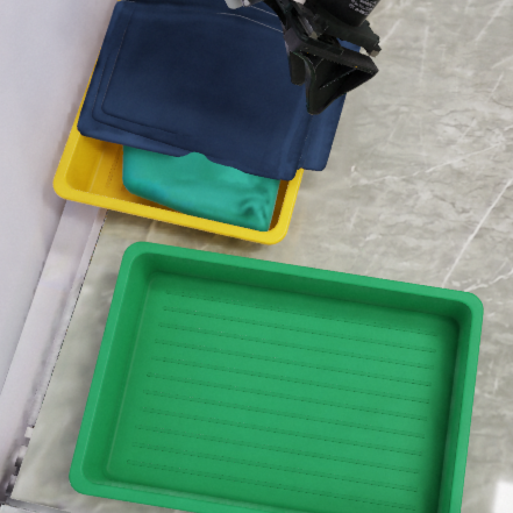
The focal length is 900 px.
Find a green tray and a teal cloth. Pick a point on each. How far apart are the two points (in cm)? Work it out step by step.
Green tray: at (190, 382), depth: about 94.0 cm
Teal cloth: at (229, 187), depth: about 94.3 cm
Offset across the image: about 20.8 cm
Depth offset = 94.3 - 94.0 = 0.3 cm
Straight-line distance = sqrt(offset across the image^2 + depth offset^2) = sqrt(20.8^2 + 0.3^2) = 20.8 cm
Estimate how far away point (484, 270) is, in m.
0.990
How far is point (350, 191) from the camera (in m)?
1.014
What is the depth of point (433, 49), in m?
1.073
